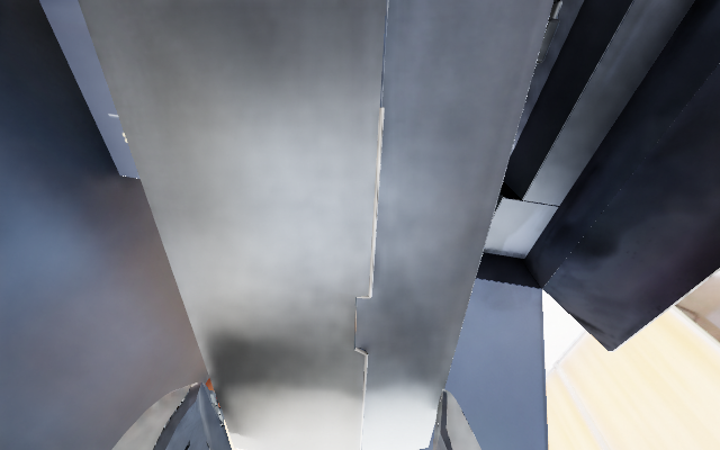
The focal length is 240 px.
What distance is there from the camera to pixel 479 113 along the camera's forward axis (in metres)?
0.052

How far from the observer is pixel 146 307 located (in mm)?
167

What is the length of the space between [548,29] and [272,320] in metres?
0.193

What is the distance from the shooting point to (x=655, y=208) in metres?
0.112

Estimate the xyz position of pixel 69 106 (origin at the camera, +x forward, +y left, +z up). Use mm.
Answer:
(128, 152, 62)

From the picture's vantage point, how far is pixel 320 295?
6.8cm

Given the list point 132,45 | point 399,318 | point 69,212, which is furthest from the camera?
point 69,212

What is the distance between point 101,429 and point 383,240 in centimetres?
21.2

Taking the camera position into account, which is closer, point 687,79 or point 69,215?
point 687,79

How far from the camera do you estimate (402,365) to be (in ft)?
0.271

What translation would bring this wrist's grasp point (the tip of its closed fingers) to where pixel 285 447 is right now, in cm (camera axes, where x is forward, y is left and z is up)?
(0.4, 2.2, -3.1)

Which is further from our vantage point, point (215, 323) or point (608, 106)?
point (608, 106)

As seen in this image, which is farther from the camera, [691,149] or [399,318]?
[691,149]

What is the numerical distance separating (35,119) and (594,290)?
299 millimetres

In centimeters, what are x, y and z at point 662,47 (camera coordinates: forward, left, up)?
(11.5, -14.2, 8.3)

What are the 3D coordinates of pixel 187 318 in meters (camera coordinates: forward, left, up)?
(0.197, 0.140, -0.076)

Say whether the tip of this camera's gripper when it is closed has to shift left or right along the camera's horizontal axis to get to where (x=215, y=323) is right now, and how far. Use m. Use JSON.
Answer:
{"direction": "left", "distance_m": 0.035}

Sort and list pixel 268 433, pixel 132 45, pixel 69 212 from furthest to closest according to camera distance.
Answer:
pixel 69 212, pixel 268 433, pixel 132 45

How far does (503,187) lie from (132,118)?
22.2 cm

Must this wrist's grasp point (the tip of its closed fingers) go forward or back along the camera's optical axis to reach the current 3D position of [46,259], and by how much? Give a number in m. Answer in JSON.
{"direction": "forward", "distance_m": 0.020}

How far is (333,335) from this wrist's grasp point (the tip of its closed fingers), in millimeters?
40

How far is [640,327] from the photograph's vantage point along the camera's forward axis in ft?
0.384

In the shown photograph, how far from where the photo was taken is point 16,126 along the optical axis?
111 mm

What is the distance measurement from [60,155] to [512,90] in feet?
0.653

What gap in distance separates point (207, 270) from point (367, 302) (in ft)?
0.148

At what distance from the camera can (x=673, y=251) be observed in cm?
10.7

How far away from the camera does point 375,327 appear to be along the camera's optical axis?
0.073 meters
